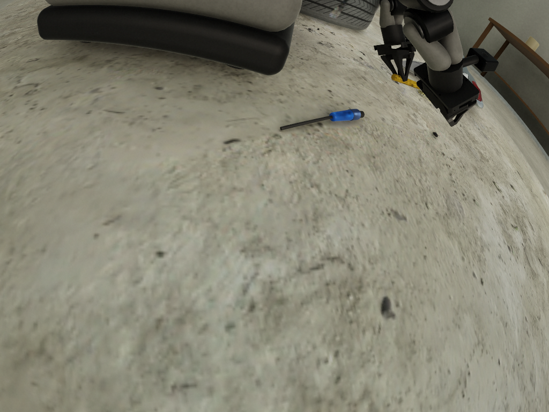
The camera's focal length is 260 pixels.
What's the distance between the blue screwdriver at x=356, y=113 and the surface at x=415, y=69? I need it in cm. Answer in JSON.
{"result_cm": 13.8}
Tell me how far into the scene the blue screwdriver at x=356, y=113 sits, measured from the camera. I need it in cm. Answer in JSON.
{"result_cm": 44.4}
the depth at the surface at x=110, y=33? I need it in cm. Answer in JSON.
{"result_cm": 29.9}
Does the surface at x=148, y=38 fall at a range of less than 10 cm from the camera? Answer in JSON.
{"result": false}
